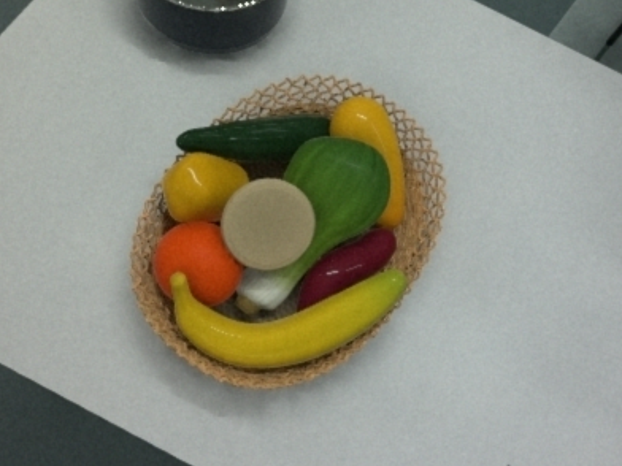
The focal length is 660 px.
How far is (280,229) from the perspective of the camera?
553 mm

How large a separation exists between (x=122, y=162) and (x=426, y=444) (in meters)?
0.39

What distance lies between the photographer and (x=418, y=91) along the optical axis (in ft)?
2.34

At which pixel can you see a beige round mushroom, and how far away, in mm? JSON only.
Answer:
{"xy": [254, 235], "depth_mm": 550}

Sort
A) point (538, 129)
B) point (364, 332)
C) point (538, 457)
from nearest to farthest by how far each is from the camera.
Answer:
point (364, 332) < point (538, 457) < point (538, 129)

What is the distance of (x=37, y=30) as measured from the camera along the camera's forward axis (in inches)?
26.66

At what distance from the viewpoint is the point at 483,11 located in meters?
0.76

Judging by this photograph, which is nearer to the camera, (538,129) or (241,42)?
(241,42)

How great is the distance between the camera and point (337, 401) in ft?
1.95

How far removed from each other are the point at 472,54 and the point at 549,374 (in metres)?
0.36

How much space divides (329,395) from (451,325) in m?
0.14

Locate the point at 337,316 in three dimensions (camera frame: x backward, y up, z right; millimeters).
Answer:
(-541, -67, 22)

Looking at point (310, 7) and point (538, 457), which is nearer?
point (538, 457)

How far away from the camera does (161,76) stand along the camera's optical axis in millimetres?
678

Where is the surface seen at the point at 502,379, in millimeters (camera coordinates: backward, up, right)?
(-619, -137, 179)

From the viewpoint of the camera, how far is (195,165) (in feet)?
1.79

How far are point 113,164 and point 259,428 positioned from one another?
283 millimetres

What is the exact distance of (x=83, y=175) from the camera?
63.3cm
